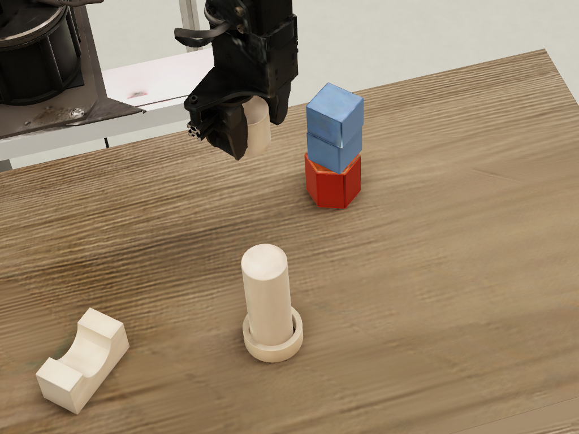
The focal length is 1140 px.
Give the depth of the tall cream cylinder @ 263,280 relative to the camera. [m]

The camera sees the tall cream cylinder @ 263,280 at a depth of 0.719 m.

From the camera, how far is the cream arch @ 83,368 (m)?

The camera depth at the cream arch @ 83,368 is 0.770 m.

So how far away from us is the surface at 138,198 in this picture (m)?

In camera coordinates, the surface at 138,198 has a depth of 0.887 m.

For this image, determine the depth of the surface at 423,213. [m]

The surface at 423,213 sits 0.863 m from the camera.

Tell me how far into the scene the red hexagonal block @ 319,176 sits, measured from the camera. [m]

The distance between the lens and the red hexagonal block @ 319,176 is 0.844 m.

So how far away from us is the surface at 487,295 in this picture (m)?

From the look of it, the surface at 487,295 is 0.811 m from the camera.

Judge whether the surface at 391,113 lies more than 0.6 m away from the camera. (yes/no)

yes

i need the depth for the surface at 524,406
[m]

The surface at 524,406 sits 0.753 m from the camera.

